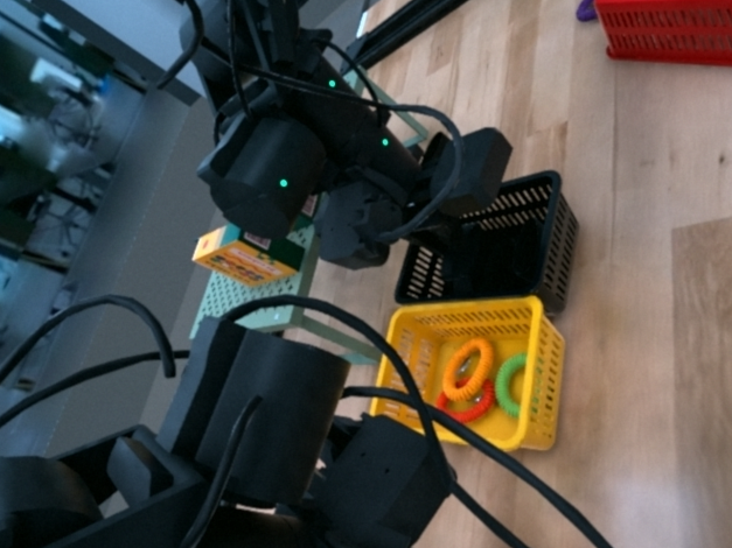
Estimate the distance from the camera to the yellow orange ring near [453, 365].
0.453 metres
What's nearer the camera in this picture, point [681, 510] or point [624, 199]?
Point [681, 510]
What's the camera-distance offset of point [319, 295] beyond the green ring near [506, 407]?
0.298 metres
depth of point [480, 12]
0.705 metres
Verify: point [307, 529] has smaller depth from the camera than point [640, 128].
Yes
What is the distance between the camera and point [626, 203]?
0.418 metres
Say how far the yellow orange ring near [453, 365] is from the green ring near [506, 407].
0.065 metres
